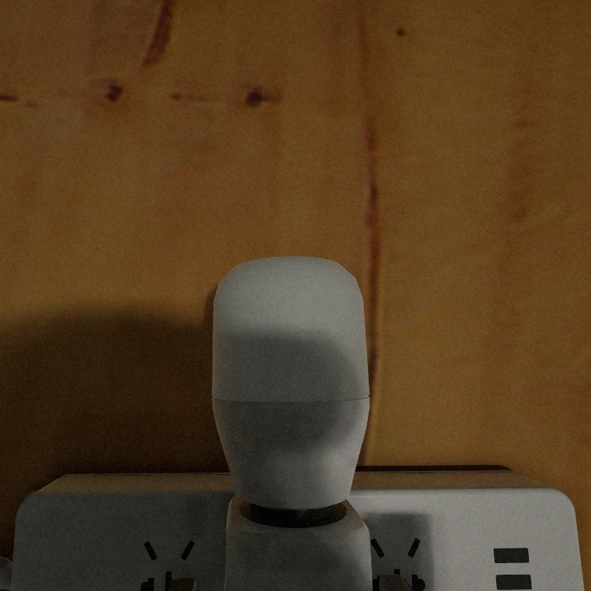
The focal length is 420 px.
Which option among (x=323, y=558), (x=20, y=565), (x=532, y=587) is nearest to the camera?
(x=323, y=558)

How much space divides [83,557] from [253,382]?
0.341ft

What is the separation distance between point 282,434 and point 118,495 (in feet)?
0.28

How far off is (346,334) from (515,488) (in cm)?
10.7

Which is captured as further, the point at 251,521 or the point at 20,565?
the point at 20,565

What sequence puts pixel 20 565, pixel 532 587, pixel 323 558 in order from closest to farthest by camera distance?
pixel 323 558 → pixel 20 565 → pixel 532 587

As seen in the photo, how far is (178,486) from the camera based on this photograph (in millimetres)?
156

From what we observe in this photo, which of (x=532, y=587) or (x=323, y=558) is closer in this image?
(x=323, y=558)

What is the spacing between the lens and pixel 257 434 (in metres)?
0.11

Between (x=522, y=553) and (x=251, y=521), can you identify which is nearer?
(x=251, y=521)

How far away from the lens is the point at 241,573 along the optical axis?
0.10 m

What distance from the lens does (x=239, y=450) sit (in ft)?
0.36

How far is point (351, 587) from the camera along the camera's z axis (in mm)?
103

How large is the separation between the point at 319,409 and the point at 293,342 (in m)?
0.02

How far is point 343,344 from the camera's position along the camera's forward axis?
0.11 m

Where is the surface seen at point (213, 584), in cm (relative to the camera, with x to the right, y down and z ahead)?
(-3.0, 10.6, 14.6)

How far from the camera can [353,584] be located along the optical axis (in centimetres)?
10.3

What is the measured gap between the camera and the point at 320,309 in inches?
4.40

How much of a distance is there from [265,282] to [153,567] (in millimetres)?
116

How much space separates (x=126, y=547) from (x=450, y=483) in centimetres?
12.7

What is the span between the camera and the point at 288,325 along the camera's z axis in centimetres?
10.9

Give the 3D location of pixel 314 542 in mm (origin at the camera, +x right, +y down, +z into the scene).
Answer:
(4, 62, 103)

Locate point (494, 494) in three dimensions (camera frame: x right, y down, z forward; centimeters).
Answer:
(7.4, 7.6, 16.4)
